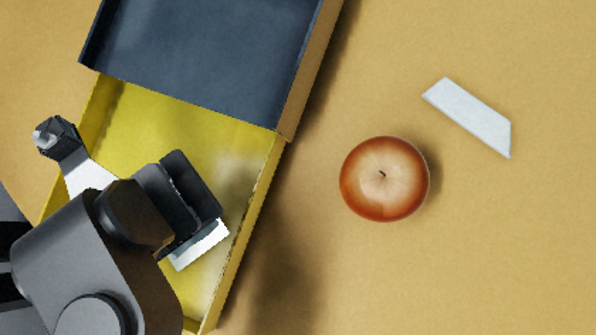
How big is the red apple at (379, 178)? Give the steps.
Physical span: about 7.9 cm
Edge pixels: (339, 178), (429, 178)
Span in pixels = 429 - 339 = 90 px
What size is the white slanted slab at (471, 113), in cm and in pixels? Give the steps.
Physical span: about 9.0 cm
Edge pixels: (432, 86), (510, 141)
Span in pixels = sqrt((510 - 432)^2 + (141 - 86)^2) = 95 px
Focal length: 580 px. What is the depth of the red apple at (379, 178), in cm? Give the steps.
Distance from the camera = focal length * physical span / span in pixels = 580 * 7.9 / 90 = 50.9 cm
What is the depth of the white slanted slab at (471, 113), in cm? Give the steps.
Distance from the camera = focal length * physical span / span in pixels = 580 * 9.0 / 95 = 54.9 cm
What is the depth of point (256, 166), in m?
0.580
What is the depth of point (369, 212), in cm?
50.3
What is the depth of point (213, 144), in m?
0.591
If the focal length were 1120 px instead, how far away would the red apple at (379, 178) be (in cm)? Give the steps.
Distance from the camera = focal length * physical span / span in pixels = 1120 * 7.9 / 90 = 98.3 cm
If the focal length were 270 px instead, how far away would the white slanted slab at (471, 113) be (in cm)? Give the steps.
Distance from the camera = focal length * physical span / span in pixels = 270 * 9.0 / 95 = 25.6 cm
